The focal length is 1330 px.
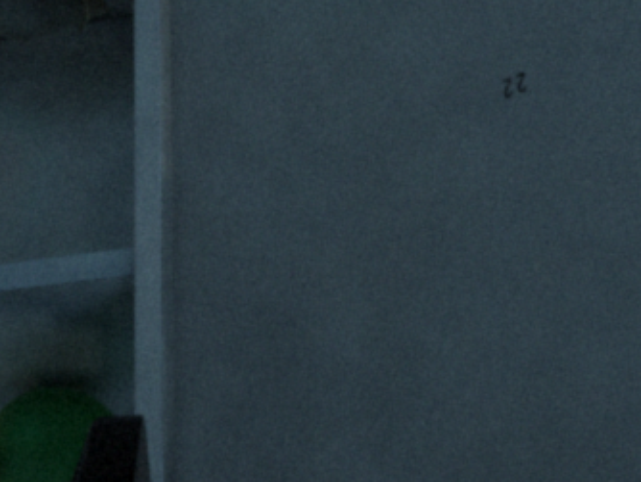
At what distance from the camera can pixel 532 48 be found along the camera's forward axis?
0.32m

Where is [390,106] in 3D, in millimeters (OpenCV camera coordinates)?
(18, -35, 351)

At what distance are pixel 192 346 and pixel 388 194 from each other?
79 millimetres

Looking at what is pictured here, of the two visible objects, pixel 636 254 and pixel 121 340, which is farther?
pixel 121 340

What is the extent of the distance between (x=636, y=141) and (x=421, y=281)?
0.06 meters

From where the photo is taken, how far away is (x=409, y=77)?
0.35m

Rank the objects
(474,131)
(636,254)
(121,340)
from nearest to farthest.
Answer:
(636,254)
(474,131)
(121,340)

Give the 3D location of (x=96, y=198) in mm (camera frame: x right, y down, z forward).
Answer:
(-122, -23, 723)

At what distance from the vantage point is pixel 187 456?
14.86 inches

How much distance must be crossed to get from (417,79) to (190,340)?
101 millimetres

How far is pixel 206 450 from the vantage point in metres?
0.37

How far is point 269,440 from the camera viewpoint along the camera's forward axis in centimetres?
35.6

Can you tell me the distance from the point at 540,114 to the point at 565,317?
4.9 centimetres

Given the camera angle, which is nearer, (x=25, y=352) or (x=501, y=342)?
(x=501, y=342)

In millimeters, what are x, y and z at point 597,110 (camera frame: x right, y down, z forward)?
(61, -29, 308)

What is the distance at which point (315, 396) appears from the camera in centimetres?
34.8

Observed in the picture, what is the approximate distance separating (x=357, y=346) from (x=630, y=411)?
3.11 inches

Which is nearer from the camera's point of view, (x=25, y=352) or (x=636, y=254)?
(x=636, y=254)

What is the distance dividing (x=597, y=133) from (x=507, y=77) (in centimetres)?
3.1

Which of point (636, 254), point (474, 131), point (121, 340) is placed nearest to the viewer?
point (636, 254)

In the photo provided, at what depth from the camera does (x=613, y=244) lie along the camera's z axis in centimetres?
29.8

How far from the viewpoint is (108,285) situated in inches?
16.07

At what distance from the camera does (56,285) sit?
406 millimetres
